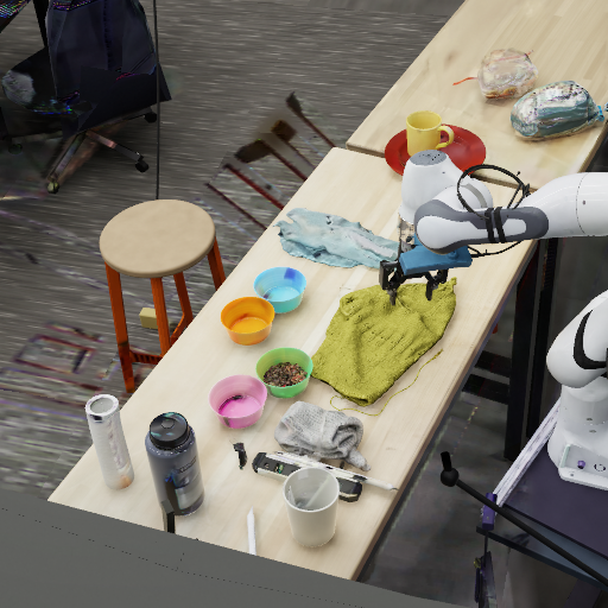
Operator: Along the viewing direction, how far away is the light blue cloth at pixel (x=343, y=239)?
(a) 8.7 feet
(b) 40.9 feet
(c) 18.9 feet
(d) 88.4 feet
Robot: a
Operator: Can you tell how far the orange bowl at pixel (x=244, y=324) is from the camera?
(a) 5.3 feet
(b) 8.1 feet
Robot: b
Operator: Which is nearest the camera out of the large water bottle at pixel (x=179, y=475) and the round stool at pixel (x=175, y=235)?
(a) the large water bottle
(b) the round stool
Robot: a
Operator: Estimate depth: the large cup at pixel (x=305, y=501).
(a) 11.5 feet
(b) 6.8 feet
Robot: b
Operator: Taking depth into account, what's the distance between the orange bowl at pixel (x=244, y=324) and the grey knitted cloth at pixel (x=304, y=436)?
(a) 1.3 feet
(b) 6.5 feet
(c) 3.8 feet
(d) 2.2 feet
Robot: a
